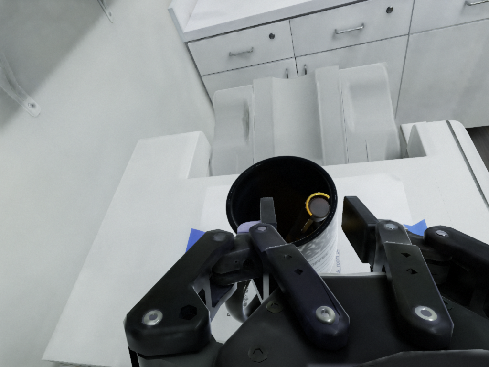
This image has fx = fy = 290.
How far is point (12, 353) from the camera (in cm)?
51.0
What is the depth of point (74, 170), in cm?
66.7
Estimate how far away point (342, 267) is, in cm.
33.6
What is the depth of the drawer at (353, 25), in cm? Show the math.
Physical span ≈ 15.9 cm
Opposite edges: (349, 5), (357, 44)
Span in the image = √((357 − 349)² + (44 − 5)²) = 40 px
Distance = focal length × physical span / span in the image = 290 × 15.9 / 40 = 115.3 cm
